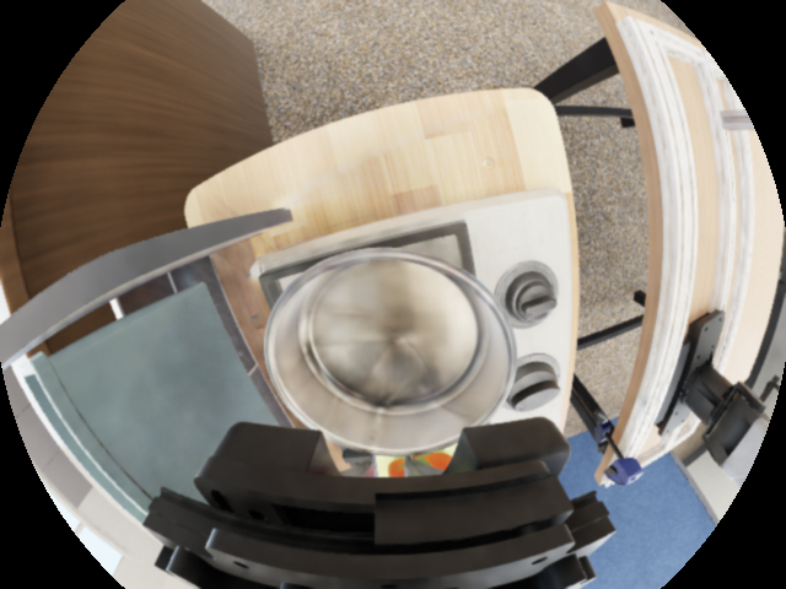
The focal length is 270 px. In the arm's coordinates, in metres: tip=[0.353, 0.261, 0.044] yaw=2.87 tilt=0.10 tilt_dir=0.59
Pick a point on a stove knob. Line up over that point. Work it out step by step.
Stove knob: at (522, 301)
Going straight down, the gripper lands at: (393, 404)
Error right in the picture ≈ 0.081 m
Error up in the picture ≈ 0.079 m
Picture right, in the arm's axes = (cos(yaw), sin(yaw)) = (cos(2.87), sin(2.87)) = (-0.963, 0.268)
Picture up, in the arm's axes = (-sin(yaw), cos(yaw)) = (-0.268, -0.963)
Move = error right * picture right + error up * picture up = 0.081 * (-0.963, 0.268) + 0.079 * (-0.268, -0.963) = (-0.099, -0.054) m
New position = tip + move = (0.353, 0.261) + (-0.099, -0.054) = (0.254, 0.207) m
Length of the move = sqrt((-0.099)^2 + (-0.054)^2) = 0.113 m
Lined up to begin with (within 0.02 m)? 0.113 >= 0.02, so no
